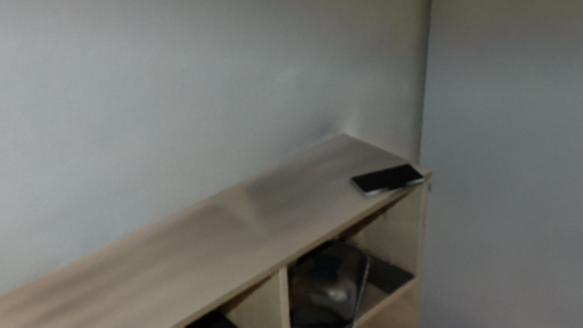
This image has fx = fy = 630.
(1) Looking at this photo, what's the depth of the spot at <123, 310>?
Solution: 0.97 m.
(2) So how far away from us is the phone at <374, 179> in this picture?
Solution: 1.26 m.
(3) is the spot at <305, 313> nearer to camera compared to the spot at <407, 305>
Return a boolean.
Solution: True
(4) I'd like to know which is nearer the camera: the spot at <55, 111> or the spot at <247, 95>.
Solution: The spot at <55, 111>.
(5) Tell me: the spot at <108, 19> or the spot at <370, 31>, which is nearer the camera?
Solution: The spot at <108, 19>.
